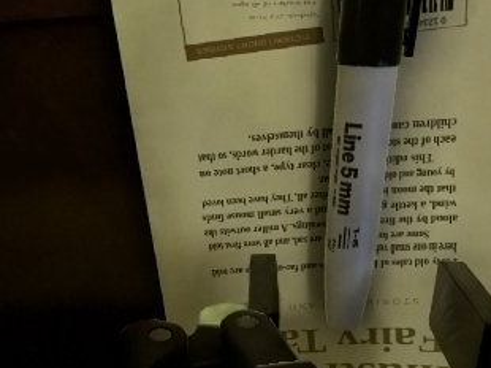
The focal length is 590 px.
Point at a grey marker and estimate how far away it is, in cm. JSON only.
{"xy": [346, 227], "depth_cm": 18.4}
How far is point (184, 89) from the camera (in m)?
0.187
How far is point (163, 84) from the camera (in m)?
0.187
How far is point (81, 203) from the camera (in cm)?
22.8
